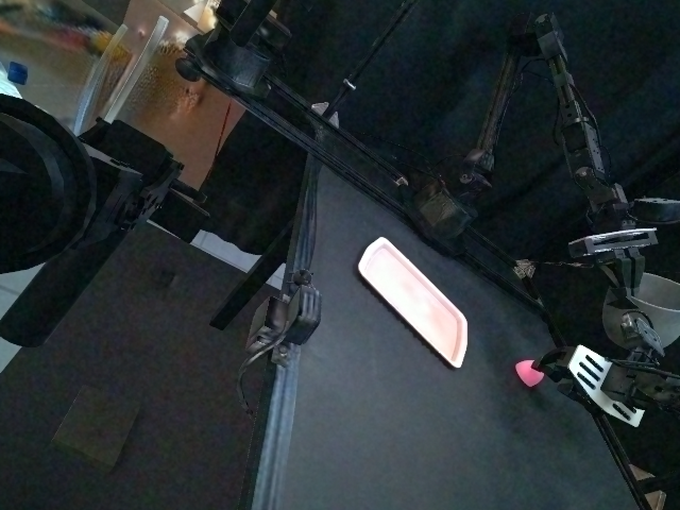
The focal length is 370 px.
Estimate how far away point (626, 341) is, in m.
0.551
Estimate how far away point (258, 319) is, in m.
0.391
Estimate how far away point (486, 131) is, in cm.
78.6
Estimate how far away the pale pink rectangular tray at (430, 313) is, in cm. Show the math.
True span ~ 22.6 cm
Opposite edges: (366, 249), (466, 349)
Span in pixels = sqrt((466 - 366)**2 + (349 - 249)**2) = 141 px
Distance from the camera = focal length * true span / span in pixels = 370 * 22.6 / 141 = 59.3 cm
